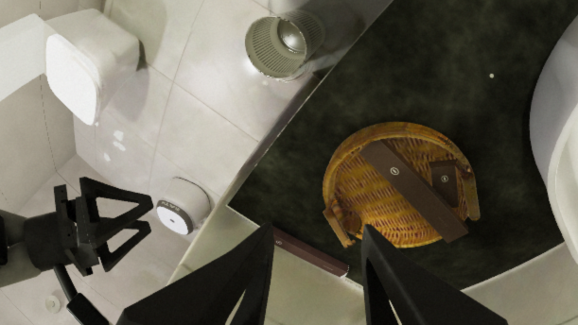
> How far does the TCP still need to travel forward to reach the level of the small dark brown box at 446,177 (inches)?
7.7
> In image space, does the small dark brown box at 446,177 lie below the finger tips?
no
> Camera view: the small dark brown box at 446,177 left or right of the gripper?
right
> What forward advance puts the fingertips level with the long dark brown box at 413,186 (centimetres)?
19.5
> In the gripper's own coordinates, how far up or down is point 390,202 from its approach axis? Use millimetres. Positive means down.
144
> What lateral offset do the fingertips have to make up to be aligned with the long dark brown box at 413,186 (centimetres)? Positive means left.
-12.1
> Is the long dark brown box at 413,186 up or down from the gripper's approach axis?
down
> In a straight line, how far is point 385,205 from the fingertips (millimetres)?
300
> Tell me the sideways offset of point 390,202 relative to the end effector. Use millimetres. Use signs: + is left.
-106
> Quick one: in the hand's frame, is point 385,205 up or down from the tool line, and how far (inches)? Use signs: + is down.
6.0
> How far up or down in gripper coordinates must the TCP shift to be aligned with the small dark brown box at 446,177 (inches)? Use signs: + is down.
3.0
